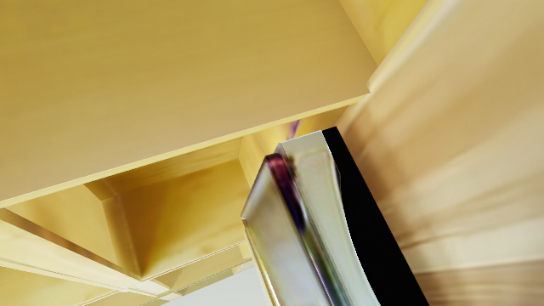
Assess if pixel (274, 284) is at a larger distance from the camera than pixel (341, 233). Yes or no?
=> yes
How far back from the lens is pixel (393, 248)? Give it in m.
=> 0.397 metres
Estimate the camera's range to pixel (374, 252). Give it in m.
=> 0.393 metres
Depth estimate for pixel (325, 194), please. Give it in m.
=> 0.406 metres
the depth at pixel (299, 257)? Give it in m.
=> 0.441 metres
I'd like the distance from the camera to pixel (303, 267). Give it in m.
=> 0.438 metres
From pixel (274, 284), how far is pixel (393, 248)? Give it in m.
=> 0.292 metres
